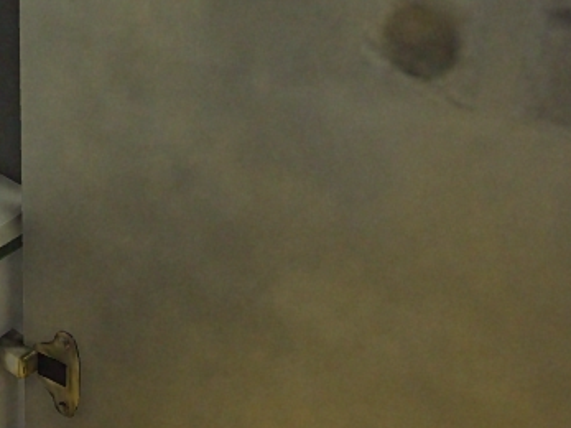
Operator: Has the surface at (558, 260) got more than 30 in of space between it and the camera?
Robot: No.
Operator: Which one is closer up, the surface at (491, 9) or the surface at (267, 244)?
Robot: The surface at (491, 9).
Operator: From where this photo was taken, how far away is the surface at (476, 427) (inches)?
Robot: 23.1 in.
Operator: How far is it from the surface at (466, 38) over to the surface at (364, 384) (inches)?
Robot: 7.4 in.
